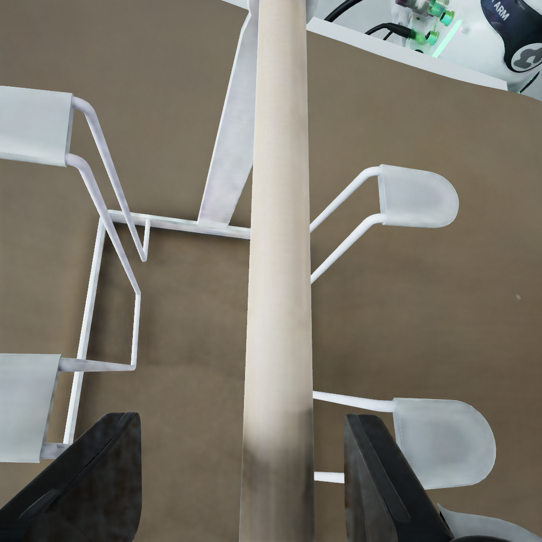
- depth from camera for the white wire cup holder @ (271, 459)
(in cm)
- 6.9 centimeters
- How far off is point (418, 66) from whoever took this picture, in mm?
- 392 millimeters
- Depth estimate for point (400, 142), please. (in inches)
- 13.7 inches
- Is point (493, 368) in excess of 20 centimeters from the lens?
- yep
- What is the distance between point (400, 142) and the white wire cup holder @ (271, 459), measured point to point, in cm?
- 33.3 centimeters
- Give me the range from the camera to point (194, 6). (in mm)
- 335 millimeters
